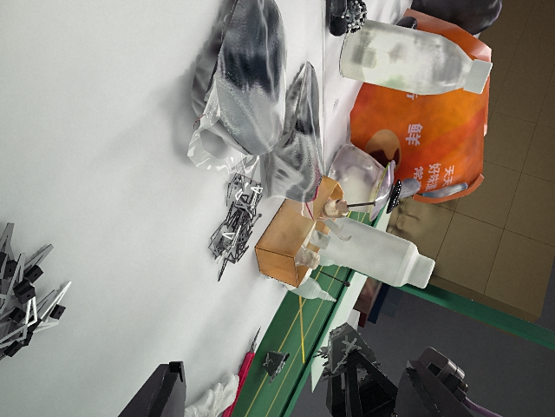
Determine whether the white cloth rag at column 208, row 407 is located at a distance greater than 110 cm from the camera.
No.
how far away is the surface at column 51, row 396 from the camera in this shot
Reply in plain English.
Judging by eye, the surface at column 51, row 396 is 25.3 cm from the camera.
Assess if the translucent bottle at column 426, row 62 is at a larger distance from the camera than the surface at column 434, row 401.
Yes.
